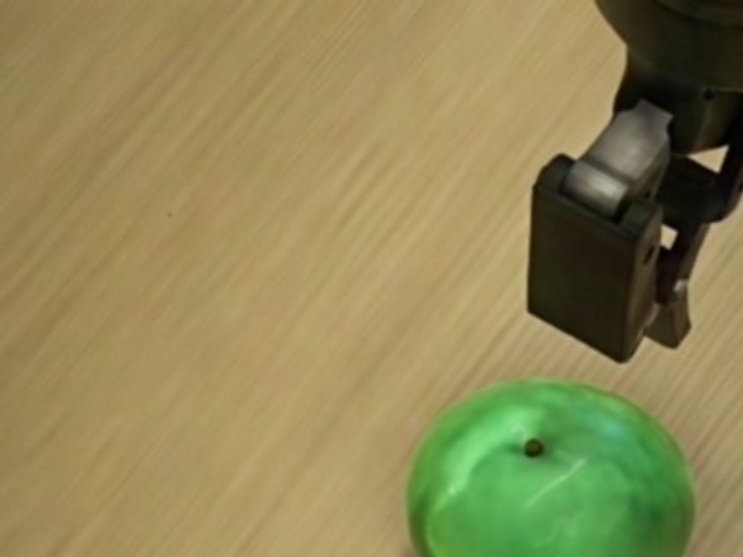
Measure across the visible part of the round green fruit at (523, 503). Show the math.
Actual size ≈ 8.3 cm
Opposite edges: (403, 503), (695, 503)
Apparent size = 695 - 403 = 292 px
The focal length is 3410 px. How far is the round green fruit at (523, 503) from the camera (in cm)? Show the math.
Depth = focal length · actual size / apparent size = 3410 · 8.3 / 292 = 96.9 cm
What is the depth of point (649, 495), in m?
0.963
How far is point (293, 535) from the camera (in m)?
1.030
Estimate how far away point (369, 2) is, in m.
1.104
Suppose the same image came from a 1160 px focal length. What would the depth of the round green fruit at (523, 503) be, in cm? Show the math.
Depth = focal length · actual size / apparent size = 1160 · 8.3 / 292 = 33.0 cm
